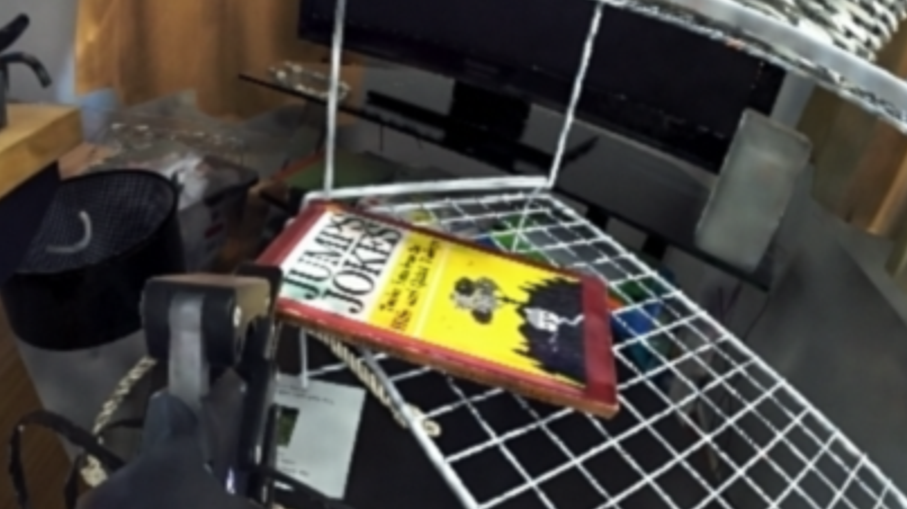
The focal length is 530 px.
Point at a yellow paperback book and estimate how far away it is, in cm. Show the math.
Position in the image: (426, 293)
Endpoints: (265, 251), (612, 351)
Apparent span = √((612 − 265)² + (351 − 251)²) = 361 px
Physical span ≈ 17.7 cm
Distance from the camera = focal length × physical span / apparent span = 530 × 17.7 / 361 = 26.0 cm
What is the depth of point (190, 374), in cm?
12.6
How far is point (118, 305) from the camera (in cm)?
58.4
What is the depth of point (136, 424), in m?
0.165
